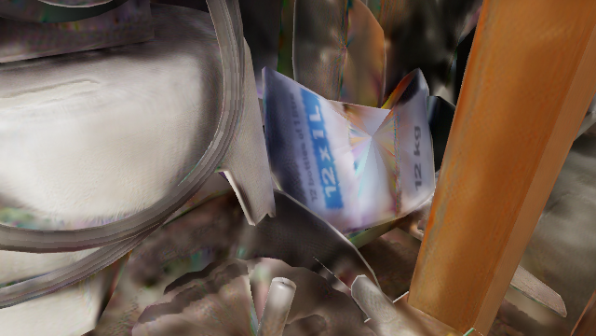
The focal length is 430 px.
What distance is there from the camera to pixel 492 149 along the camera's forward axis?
0.754ft

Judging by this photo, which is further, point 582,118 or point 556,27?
point 582,118

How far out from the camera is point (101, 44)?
256 mm

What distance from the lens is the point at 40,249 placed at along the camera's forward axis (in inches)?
6.33

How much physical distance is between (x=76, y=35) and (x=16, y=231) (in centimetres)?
13.5

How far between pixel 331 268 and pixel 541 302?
268mm

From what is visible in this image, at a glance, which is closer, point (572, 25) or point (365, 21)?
point (572, 25)

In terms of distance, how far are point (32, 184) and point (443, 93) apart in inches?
23.19

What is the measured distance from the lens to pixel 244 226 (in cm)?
35.9

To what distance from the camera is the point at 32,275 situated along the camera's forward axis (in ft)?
0.668

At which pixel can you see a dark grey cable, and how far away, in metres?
[214,152], 0.208 metres

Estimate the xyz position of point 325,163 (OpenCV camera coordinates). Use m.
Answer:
(0.028, -0.004, 0.443)

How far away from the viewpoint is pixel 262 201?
324mm

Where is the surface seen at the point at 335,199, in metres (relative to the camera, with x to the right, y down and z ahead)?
(0.040, 0.033, 0.449)

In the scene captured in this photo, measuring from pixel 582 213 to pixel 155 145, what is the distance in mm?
888

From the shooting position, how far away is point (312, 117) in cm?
43.4

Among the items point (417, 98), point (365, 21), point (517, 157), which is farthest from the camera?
point (417, 98)

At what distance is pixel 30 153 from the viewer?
18.6cm
